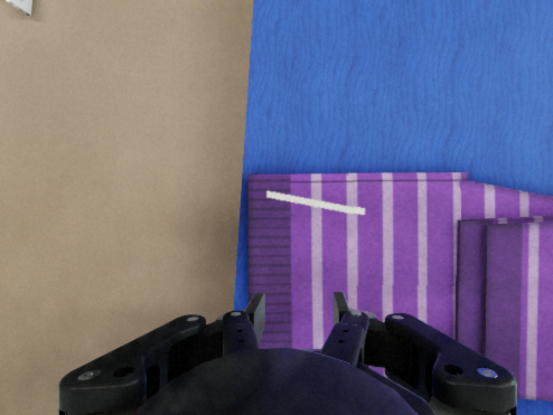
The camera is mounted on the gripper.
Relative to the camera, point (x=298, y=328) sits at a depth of 9.1 inches.
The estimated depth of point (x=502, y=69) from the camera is 8.7 inches.
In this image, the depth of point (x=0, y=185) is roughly 14.7 inches.
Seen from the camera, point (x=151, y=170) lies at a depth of 14.0 inches.
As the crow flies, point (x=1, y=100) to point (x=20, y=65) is 1.7 inches.
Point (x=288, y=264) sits 9.1 inches from the camera.
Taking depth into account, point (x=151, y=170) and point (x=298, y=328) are 9.2 inches apart.
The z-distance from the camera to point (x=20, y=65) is 14.5 inches.
